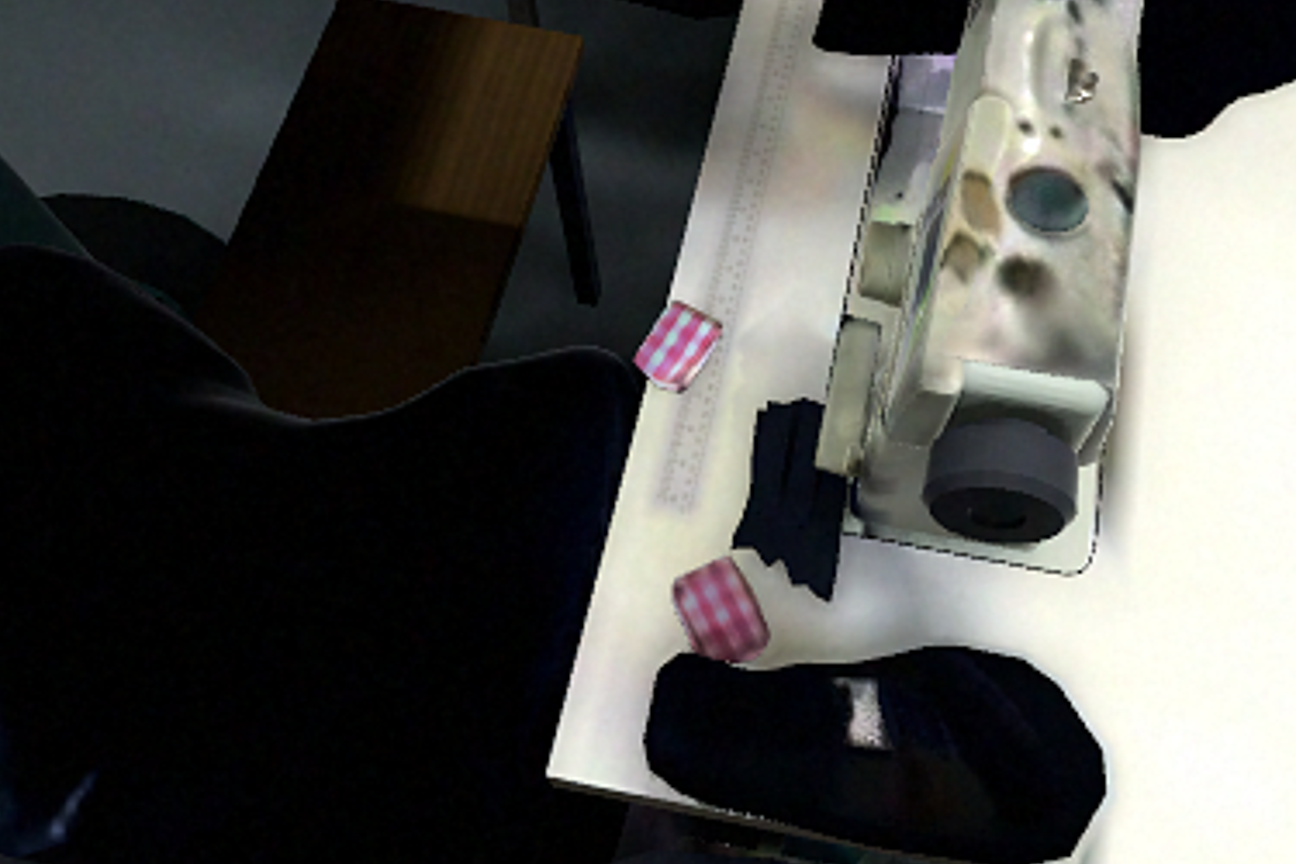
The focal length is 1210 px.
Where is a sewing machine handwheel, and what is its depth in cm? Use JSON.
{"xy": [979, 499], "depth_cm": 56.7}
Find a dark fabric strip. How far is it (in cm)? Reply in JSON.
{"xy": [775, 444], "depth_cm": 78.2}
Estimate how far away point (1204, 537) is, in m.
0.774
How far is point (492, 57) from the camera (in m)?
1.294
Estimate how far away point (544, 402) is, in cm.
81.3
